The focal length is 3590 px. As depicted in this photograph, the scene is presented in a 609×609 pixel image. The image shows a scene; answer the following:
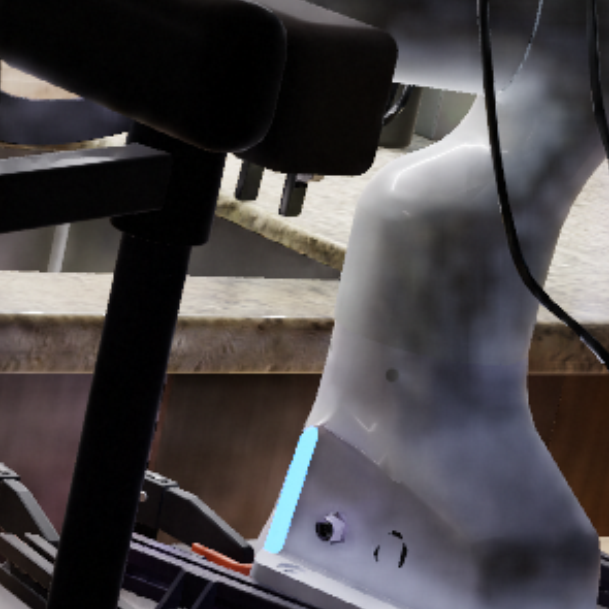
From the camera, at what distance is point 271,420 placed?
7.583ft

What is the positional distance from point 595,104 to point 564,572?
0.842ft

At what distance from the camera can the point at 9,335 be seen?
210.4 centimetres

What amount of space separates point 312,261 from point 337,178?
23.0cm

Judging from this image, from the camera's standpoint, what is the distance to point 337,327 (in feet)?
6.512

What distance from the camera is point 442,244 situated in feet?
6.334

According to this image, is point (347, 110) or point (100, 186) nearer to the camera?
point (347, 110)

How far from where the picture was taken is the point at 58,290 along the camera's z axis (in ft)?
7.187

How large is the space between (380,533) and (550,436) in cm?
56.4

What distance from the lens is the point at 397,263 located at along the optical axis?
1.941 meters

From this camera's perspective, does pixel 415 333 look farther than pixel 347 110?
Yes

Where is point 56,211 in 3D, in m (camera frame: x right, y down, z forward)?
(-0.110, -0.041, 1.607)

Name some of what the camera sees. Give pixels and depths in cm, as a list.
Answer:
- rounded rectangular box (306, 95): 146.7 cm

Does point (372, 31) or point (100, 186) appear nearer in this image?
point (372, 31)

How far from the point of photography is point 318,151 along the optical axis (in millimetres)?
1481

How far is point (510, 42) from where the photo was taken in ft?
6.260

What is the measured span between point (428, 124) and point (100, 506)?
4.350ft

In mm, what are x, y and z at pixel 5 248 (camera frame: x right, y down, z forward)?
(-225, -42, 2717)
